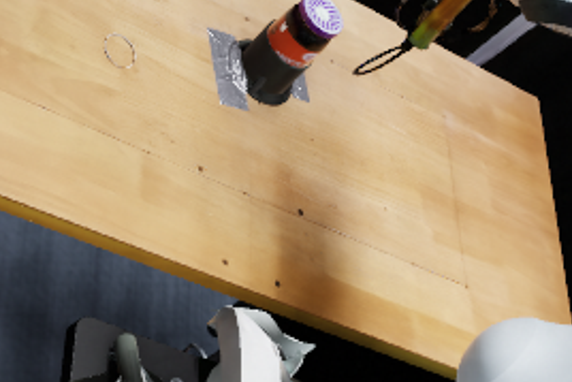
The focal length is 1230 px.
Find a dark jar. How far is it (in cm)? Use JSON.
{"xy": [287, 37], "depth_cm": 160.6}
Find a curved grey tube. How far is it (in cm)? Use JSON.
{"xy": [124, 359], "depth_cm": 135.3}
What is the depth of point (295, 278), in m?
1.572
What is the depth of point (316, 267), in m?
1.602
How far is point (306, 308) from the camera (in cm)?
156.1
